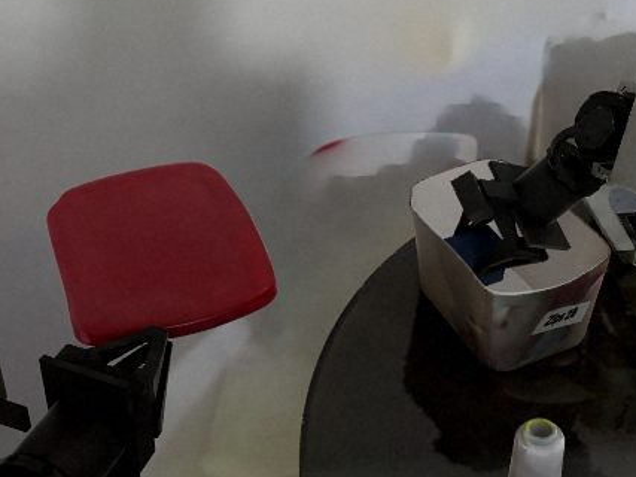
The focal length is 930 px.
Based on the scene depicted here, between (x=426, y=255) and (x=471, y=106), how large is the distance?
30.3 cm

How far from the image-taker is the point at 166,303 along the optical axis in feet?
2.407

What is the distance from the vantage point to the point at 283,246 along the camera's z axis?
1.301m

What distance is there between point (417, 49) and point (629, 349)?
0.441m

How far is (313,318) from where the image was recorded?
138.3cm

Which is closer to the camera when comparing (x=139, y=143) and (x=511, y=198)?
(x=511, y=198)

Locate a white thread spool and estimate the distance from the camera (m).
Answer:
(539,476), 0.727 m

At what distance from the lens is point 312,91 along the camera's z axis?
116.2 centimetres

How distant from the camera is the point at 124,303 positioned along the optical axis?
2.402 ft

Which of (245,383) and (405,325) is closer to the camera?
(405,325)

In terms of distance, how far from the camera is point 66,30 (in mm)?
1094

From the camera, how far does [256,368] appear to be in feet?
4.710

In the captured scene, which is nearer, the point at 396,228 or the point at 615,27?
the point at 615,27

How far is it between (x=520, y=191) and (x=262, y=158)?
41.1cm

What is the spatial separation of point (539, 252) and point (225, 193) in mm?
327

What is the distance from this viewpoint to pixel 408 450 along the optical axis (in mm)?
861

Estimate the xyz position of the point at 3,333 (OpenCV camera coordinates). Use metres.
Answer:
(-0.456, 0.138, 1.357)

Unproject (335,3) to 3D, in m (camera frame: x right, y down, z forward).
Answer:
(0.021, -0.277, 1.097)
